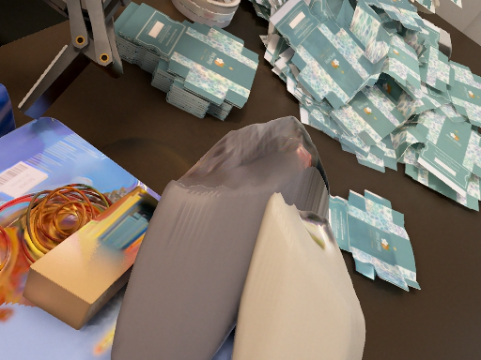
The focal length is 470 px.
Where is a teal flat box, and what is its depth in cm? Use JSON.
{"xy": [220, 60], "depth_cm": 57.4}
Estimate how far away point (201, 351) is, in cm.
26.3
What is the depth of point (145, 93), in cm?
52.4
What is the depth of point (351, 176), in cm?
59.8
